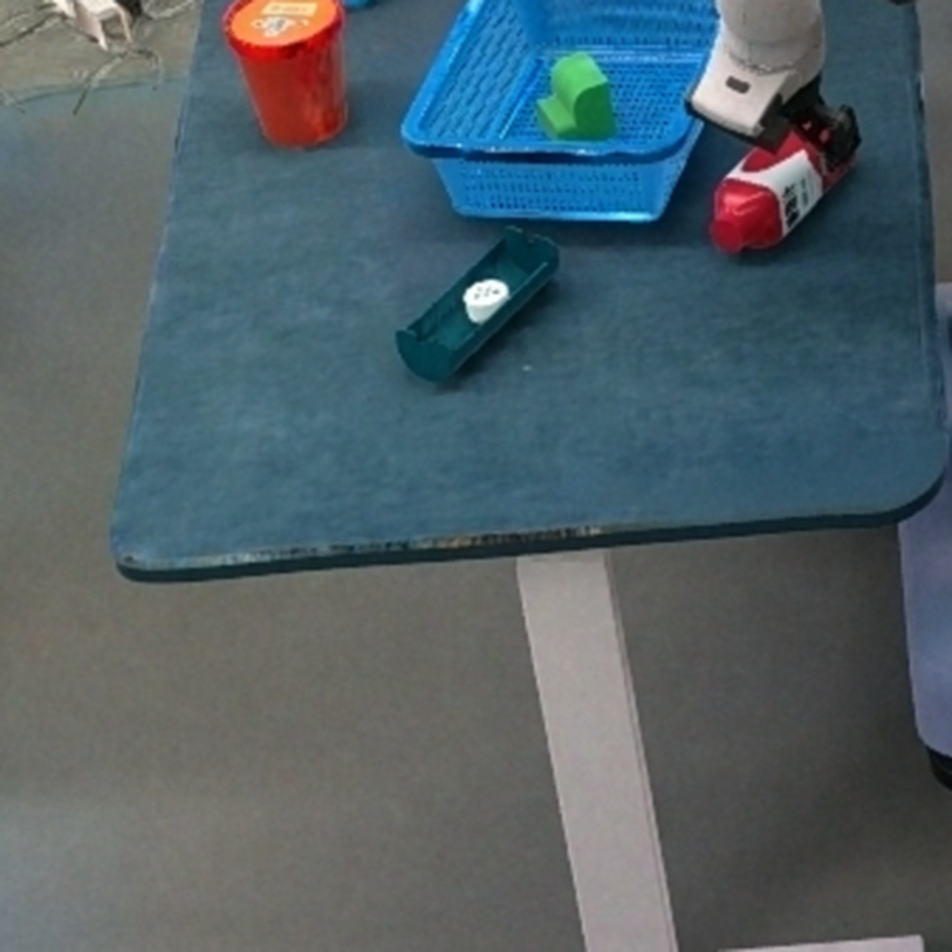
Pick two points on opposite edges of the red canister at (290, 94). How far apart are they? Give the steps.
Real size ~ 8.7 cm
Edge pixels: (254, 101), (344, 84)
Size in pixels = sqrt((344 - 254)**2 + (101 - 84)**2) = 92 px
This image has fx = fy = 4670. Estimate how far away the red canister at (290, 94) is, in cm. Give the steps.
Depth = focal length * real size / size in pixels = 4670 * 8.7 / 92 = 441.6 cm
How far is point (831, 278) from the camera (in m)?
4.141
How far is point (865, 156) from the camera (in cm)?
428.7
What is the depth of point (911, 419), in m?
3.950
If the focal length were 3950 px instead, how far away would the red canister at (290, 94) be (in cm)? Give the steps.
Depth = focal length * real size / size in pixels = 3950 * 8.7 / 92 = 373.5 cm
